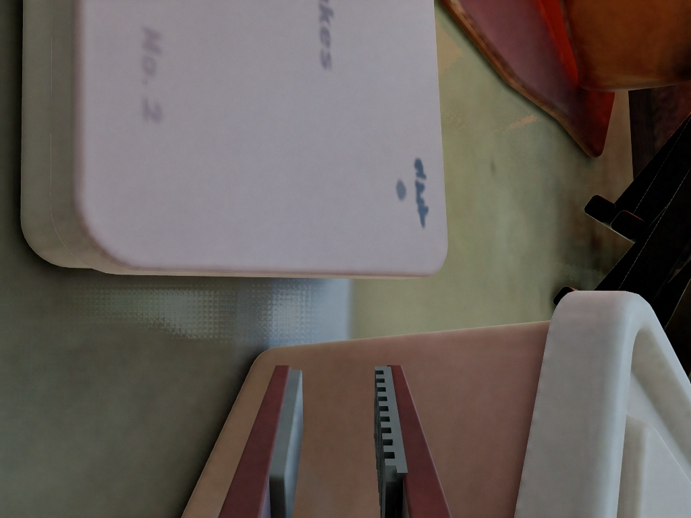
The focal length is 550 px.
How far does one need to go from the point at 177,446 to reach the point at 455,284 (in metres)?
0.257

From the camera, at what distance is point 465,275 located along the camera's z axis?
1.467 feet

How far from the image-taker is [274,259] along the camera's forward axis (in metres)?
0.205

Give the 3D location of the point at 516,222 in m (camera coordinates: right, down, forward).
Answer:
(0.165, -0.035, 0.527)

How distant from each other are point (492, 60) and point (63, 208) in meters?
0.441

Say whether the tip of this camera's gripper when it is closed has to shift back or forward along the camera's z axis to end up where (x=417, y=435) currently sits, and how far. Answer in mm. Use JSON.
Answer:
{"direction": "back", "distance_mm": 31}

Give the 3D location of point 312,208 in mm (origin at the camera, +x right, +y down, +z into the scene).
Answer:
(-14, -21, 222)

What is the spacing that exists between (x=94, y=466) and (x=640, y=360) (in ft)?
0.685

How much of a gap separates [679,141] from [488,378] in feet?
1.764

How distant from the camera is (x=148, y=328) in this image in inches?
9.51

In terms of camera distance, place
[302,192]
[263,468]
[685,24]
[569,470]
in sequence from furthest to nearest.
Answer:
[685,24] > [302,192] > [569,470] > [263,468]

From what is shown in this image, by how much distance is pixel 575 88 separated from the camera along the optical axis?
0.648 meters

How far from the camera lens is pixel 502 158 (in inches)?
20.37

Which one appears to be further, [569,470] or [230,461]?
[230,461]

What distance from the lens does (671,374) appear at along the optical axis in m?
0.191

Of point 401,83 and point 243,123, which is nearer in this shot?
point 243,123

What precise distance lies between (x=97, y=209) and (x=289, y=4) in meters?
0.121

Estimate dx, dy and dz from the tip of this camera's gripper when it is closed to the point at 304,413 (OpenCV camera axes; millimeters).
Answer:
(-15, 28, 86)

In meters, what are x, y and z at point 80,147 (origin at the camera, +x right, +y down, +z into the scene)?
(-0.076, -0.032, 0.156)

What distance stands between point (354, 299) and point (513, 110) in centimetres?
31.2

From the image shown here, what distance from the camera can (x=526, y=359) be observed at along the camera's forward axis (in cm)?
17.5

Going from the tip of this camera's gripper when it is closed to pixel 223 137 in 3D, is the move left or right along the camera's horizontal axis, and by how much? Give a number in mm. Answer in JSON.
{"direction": "left", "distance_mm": 41}

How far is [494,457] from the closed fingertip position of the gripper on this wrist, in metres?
0.055

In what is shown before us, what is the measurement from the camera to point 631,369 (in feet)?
0.616

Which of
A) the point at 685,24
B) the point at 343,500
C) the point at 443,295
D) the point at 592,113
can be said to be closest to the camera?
the point at 343,500

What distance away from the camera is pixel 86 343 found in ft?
0.727

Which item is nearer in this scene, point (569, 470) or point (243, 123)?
point (569, 470)
